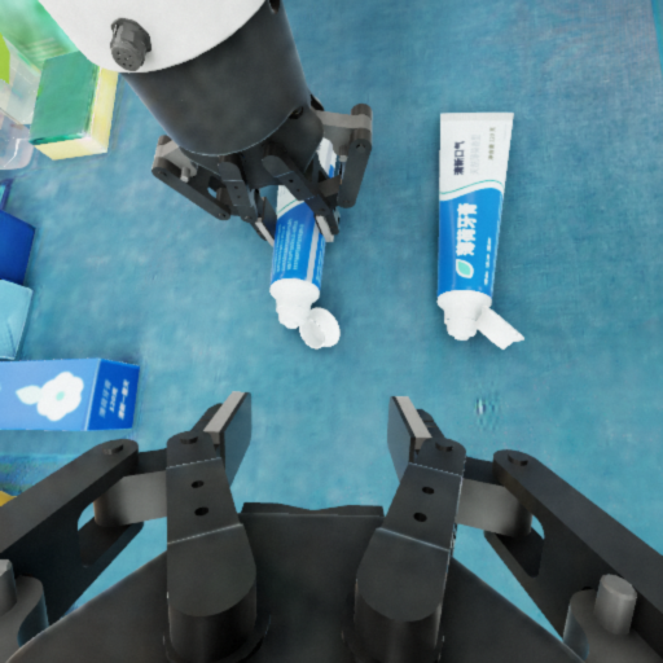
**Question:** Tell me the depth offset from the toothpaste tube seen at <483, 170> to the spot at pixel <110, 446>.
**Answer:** -18.9 cm.

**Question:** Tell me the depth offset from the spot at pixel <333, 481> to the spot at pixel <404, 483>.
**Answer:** -19.9 cm.

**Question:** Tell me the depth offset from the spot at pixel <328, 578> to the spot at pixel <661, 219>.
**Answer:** 20.9 cm.

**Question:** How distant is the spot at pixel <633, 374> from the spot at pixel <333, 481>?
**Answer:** 22.2 cm.

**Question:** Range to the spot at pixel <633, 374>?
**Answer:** 25.4 cm.

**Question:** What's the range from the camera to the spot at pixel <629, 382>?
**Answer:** 25.4 cm.

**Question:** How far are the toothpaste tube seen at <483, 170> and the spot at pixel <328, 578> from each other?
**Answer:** 30.2 cm.

